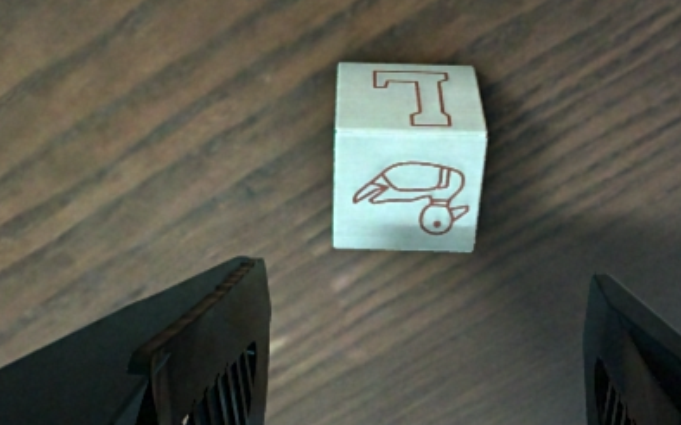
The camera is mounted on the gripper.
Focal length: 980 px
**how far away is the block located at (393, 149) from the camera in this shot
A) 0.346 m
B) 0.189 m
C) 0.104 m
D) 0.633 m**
B

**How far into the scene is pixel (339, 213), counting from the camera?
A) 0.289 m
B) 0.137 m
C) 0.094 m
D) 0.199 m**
D

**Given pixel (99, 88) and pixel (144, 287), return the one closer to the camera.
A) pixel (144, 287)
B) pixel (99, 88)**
B

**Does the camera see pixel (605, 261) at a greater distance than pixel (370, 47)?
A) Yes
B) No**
A

